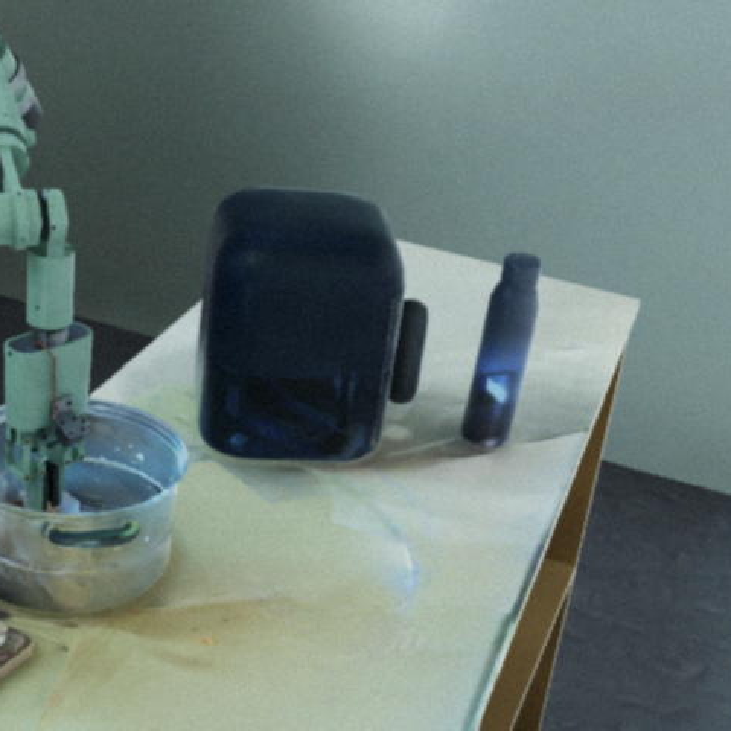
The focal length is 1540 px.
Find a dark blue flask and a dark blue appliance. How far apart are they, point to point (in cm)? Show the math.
Dark blue flask: at (498, 418), depth ~ 212.5 cm
Dark blue appliance: at (344, 349), depth ~ 196.9 cm
Gap in the image plane ~ 22.8 cm
Depth gap = 212.5 - 196.9 = 15.6 cm
Distance = sqrt(gap in the image plane**2 + depth gap**2) = sqrt(22.8**2 + 15.6**2) = 27.6 cm
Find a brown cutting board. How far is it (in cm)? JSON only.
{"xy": [0, 655], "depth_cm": 159.3}
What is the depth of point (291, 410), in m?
2.00
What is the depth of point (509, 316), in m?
2.06
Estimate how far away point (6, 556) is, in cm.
165.3
